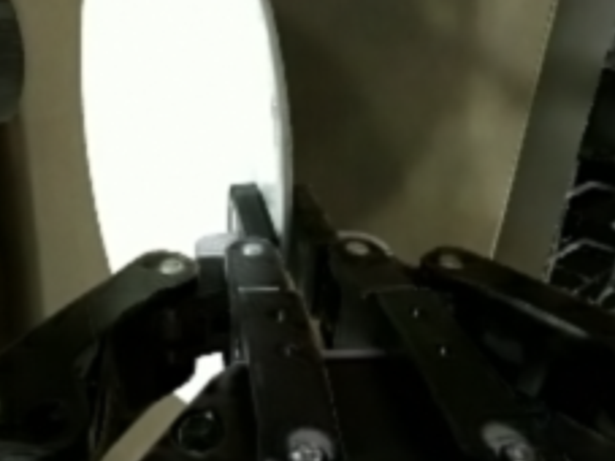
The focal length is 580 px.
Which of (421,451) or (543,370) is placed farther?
(543,370)

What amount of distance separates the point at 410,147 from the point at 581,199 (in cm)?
64.1

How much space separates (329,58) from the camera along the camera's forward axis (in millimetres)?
227

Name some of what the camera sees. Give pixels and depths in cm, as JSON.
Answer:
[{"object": "white plate", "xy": [185, 12], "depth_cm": 19.4}]

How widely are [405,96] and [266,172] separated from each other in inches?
2.92

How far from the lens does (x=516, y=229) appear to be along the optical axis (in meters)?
0.203

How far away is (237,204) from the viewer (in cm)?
15.2

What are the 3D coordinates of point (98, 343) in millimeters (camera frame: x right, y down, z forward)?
(-34, 18, 91)

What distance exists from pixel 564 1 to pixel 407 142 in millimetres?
64

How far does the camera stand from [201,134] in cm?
19.7

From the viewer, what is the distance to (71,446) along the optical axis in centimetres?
7.8

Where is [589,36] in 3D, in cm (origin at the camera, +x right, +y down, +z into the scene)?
(8.0, -5.8, 18.6)

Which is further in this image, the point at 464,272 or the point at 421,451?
the point at 464,272

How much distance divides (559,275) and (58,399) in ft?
2.723

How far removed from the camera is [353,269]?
125mm

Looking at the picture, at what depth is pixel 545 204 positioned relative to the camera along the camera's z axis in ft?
0.694

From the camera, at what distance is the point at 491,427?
8.5 cm
